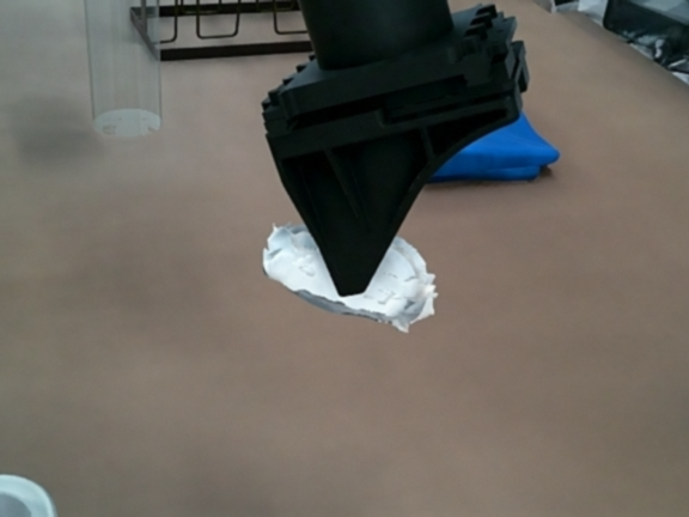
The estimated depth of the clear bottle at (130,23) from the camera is 0.793 meters.
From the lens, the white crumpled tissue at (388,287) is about 0.438 meters away.
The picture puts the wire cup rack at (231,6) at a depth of 1.135 meters.
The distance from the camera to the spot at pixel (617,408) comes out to 0.602 meters.
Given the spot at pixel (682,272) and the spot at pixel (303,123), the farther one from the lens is the spot at pixel (682,272).
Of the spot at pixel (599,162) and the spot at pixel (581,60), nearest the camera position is the spot at pixel (599,162).
